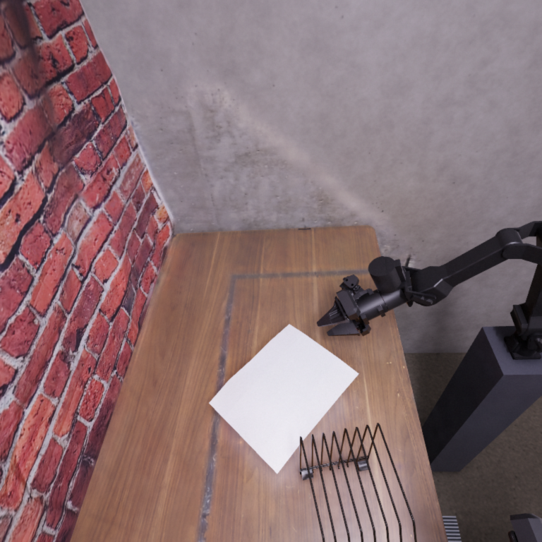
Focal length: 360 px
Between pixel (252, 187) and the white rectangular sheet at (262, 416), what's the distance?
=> 29 inches
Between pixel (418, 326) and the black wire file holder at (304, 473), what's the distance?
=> 46 inches
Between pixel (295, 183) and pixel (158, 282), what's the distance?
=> 22 inches
